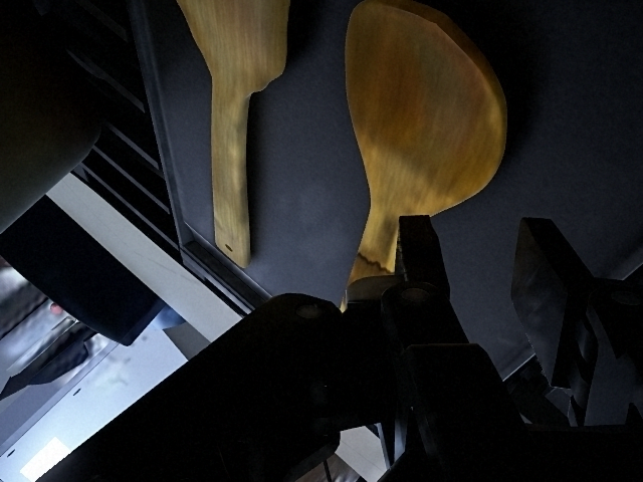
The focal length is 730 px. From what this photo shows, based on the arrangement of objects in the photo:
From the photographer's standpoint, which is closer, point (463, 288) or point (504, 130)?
point (504, 130)

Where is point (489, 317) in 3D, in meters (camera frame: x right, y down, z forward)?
(0.070, 0.032, 0.303)

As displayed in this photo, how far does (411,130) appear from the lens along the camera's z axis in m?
0.239

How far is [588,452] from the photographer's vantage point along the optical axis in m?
0.092

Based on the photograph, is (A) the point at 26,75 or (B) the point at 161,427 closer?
(B) the point at 161,427

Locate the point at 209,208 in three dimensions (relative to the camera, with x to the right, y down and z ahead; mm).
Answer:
(-70, -20, 453)

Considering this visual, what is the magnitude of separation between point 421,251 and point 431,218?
135mm

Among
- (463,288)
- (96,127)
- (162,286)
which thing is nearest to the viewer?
(463,288)

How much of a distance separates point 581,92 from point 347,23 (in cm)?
8.1

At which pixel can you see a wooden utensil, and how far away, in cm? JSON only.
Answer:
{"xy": [252, 32], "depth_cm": 25.5}

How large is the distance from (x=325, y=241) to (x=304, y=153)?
65 millimetres

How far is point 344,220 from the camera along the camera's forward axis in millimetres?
333

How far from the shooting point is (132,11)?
326mm

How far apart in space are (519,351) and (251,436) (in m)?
0.217

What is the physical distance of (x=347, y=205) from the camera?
32.1cm

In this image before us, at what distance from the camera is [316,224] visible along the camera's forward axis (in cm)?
35.7

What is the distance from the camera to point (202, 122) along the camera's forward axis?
14.43 inches

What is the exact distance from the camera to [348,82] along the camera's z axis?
0.239 m
